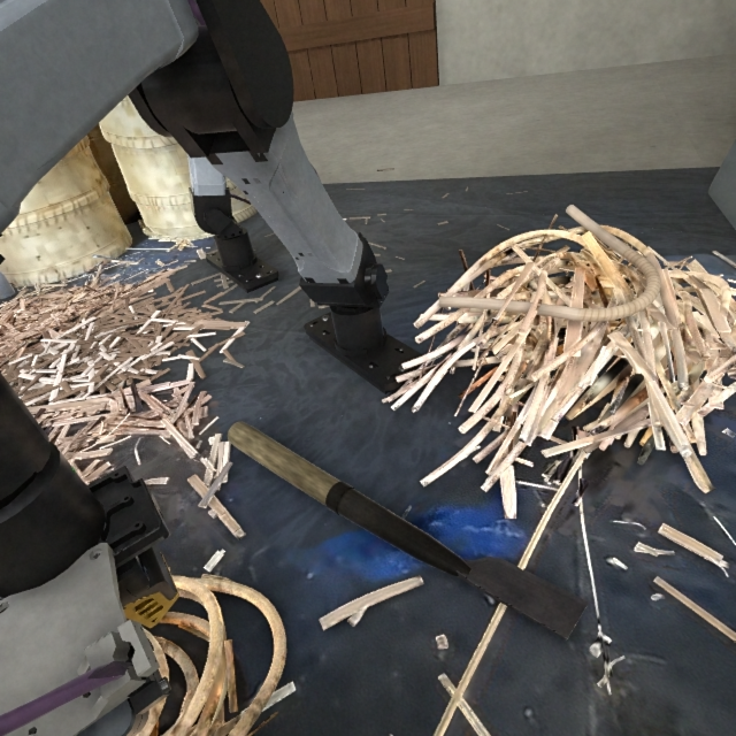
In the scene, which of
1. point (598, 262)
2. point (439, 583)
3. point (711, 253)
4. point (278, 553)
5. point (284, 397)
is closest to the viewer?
point (439, 583)

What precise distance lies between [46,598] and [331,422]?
0.354 metres

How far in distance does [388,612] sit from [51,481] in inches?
10.14

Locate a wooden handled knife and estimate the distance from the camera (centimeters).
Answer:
(489, 574), 37.2 centimeters

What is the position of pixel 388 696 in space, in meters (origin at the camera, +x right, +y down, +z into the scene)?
(0.013, 0.219, 0.324)

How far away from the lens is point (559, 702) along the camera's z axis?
308 millimetres

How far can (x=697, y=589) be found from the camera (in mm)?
351

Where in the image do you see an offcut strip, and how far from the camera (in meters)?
(681, 541), 0.373 meters

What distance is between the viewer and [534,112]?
1.763 metres

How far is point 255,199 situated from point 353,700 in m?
0.382

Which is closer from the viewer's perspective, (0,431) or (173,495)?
(0,431)

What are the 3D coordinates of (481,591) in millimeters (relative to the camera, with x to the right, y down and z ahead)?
(87, 171, 372)

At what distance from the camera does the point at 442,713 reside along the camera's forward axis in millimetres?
312

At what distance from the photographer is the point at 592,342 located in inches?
17.27

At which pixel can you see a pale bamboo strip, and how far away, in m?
[488,258], 0.501 m

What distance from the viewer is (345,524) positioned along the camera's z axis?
438 mm

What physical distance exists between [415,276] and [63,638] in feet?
2.315

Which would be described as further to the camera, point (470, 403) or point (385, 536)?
point (470, 403)

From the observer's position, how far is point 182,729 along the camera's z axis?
28.2 centimetres

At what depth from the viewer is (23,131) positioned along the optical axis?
19.4 centimetres
